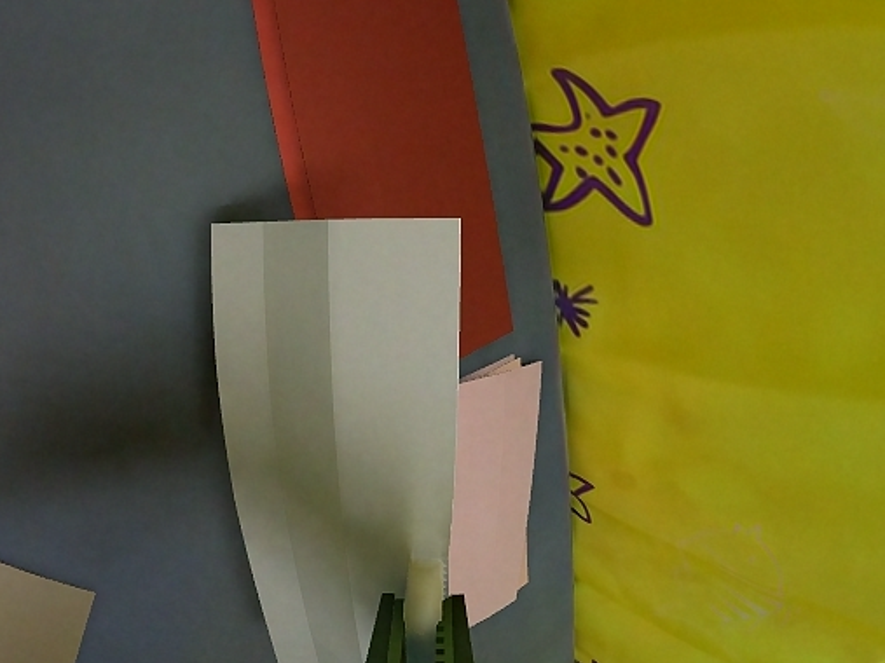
how far in front of the tool tip is the beige envelope @ (6, 616), along the approach
Answer in centimetres.
Answer: 1.4
Distance from the jaw tips to the red envelope @ (267, 49) along the approach axis, in centimetres?
Answer: 10.3
Determine the left-right offset of the red envelope @ (267, 49) from the fingertips. Answer in centimetres. Positive means right.
Answer: -7.2
Which horizontal and vertical shift centers the end effector on the beige envelope @ (6, 616), in centimetres? Count right and down as positive.
Answer: [-20.2, 6.9]
